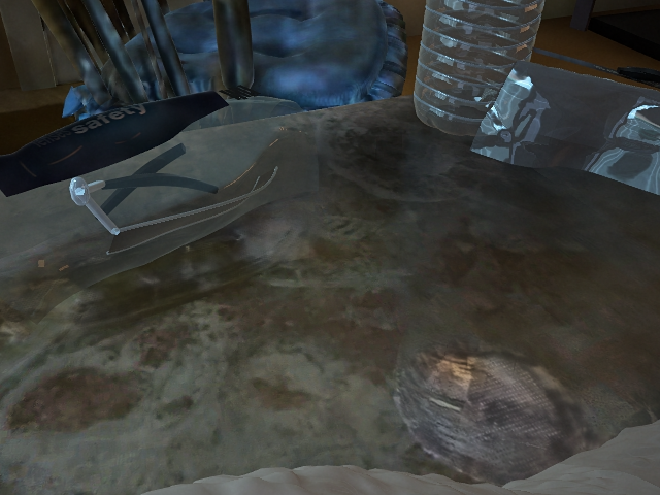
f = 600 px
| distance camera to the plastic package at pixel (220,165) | 243 millimetres |
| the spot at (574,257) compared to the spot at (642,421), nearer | The spot at (642,421) |
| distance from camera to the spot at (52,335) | 222 millimetres |
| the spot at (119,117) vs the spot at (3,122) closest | The spot at (119,117) |
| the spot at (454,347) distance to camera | 229 millimetres |
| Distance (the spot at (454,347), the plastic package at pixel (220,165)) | 117 millimetres |
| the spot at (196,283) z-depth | 250 millimetres |
